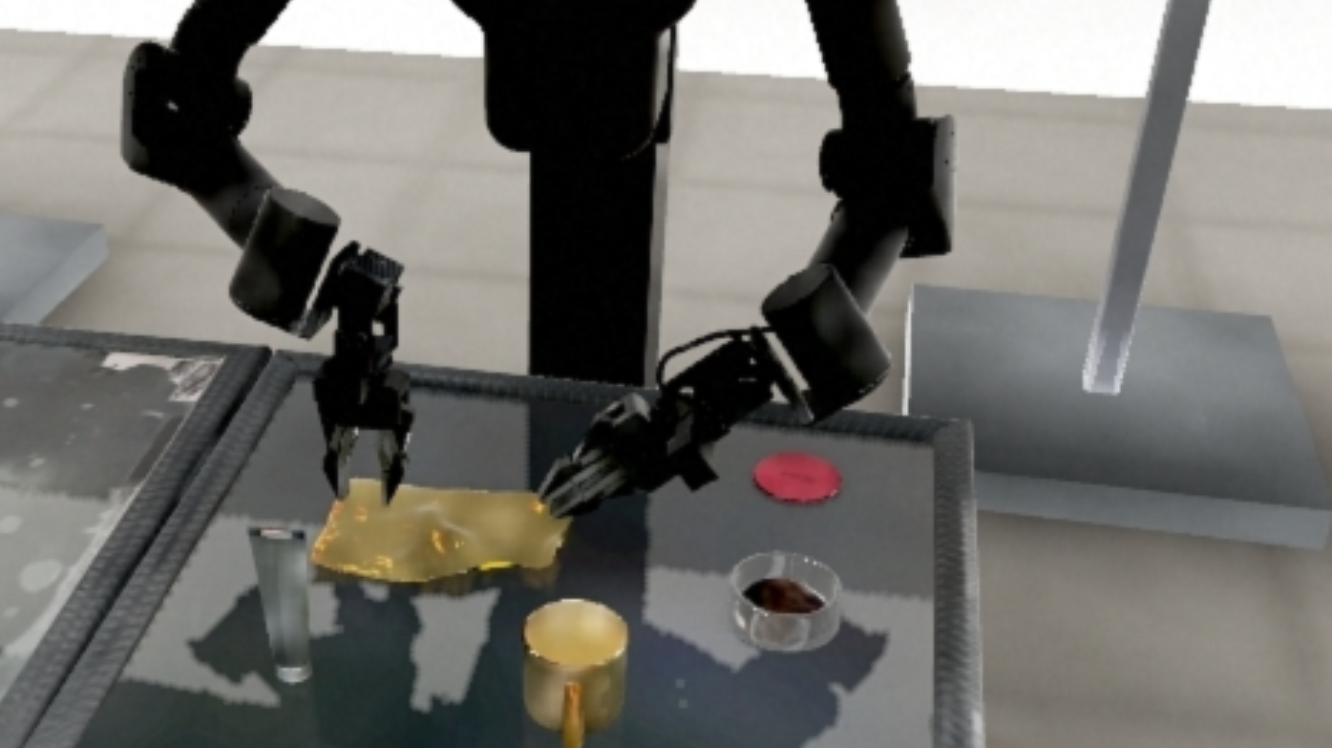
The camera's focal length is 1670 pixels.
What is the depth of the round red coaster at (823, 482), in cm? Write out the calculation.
Real span ~ 9.1 cm
Edges: (754, 477), (839, 477)
Span in pixels = 839 - 754 = 85 px
Distance from the camera = focal length * real span / span in pixels = 1670 * 9.1 / 85 = 178.8 cm
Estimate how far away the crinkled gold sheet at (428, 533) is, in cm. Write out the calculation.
Real span ~ 24.6 cm
Edges: (326, 525), (561, 545)
Span in pixels = sqrt((561 - 326)**2 + (545 - 525)**2) = 236 px
Distance from the camera = focal length * real span / span in pixels = 1670 * 24.6 / 236 = 174.1 cm
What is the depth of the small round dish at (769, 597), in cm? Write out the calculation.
Real span ~ 10.7 cm
Edges: (725, 601), (841, 601)
Span in pixels = 841 - 725 = 116 px
Distance from the camera = focal length * real span / span in pixels = 1670 * 10.7 / 116 = 154.0 cm
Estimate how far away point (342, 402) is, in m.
1.549
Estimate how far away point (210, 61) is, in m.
1.756
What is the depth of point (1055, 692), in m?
2.566
